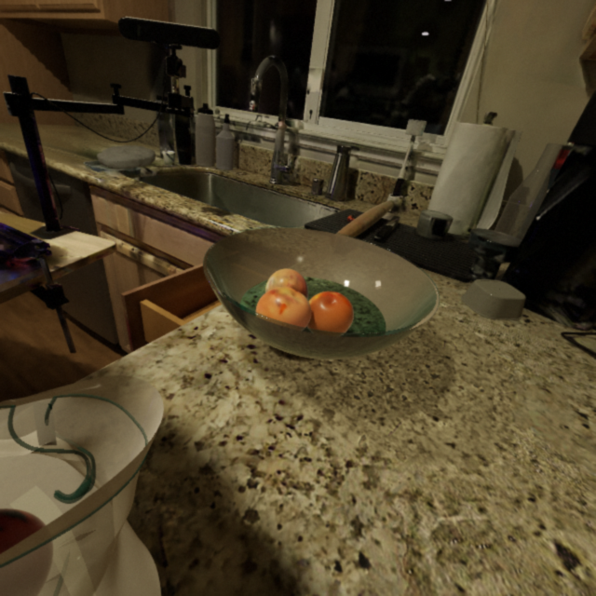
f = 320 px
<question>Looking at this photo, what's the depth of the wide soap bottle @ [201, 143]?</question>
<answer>Approx. 1358 mm</answer>
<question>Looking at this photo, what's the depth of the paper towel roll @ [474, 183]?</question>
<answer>Approx. 870 mm</answer>
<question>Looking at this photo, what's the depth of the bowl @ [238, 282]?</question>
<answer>Approx. 443 mm</answer>
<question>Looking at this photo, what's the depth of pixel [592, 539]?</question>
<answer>Approx. 256 mm</answer>
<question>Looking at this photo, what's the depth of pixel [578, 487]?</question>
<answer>Approx. 294 mm</answer>
